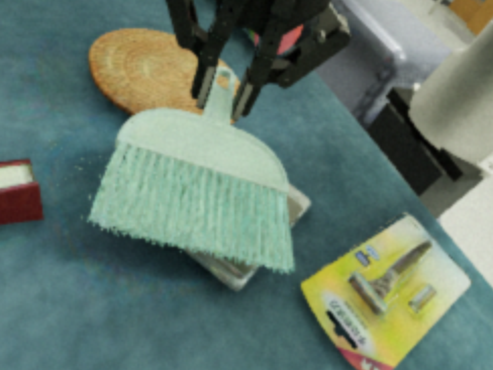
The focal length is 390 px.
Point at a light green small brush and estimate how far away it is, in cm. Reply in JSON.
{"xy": [207, 219], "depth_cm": 24.3}
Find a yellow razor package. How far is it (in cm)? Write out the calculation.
Pixel: (362, 296)
Edge pixels: (349, 249), (422, 335)
Apparent span = sqrt((422 - 349)^2 + (335 - 249)^2) = 113 px
Physical span ≈ 9.5 cm
Depth = focal length * physical span / apparent span = 390 * 9.5 / 113 = 32.8 cm
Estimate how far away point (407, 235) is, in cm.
40.3
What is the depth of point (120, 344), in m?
0.242
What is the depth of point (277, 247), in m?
0.252
